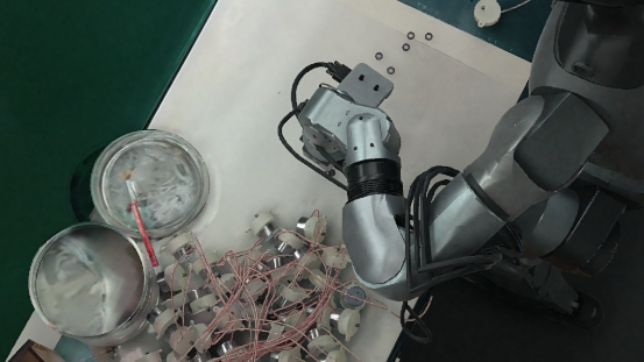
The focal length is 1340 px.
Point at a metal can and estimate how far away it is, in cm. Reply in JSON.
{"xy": [100, 262], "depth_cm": 151.6}
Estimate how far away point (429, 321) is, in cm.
228.5
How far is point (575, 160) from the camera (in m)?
1.24
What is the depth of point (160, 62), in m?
1.64
